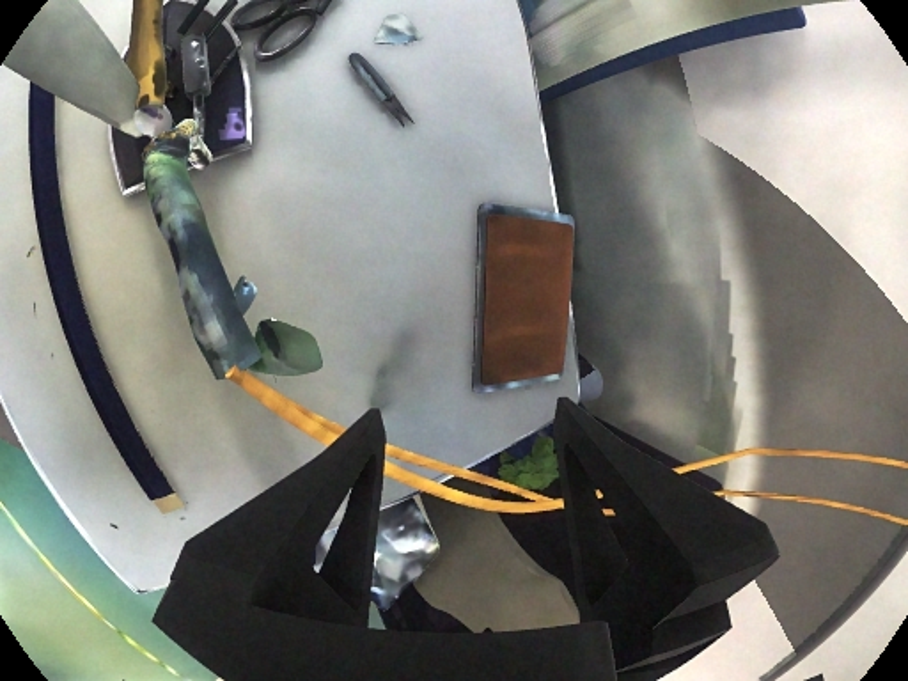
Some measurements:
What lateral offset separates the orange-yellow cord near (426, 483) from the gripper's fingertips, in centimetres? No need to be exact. It's 2 centimetres to the left.
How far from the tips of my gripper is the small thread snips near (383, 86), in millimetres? Close to 374 millimetres.
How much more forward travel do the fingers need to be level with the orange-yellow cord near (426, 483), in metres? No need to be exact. 0.04 metres forward.
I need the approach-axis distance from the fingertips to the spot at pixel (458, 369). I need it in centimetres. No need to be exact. About 28 centimetres.
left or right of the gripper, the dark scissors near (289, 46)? I'm going with left.
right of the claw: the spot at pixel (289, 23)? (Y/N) N
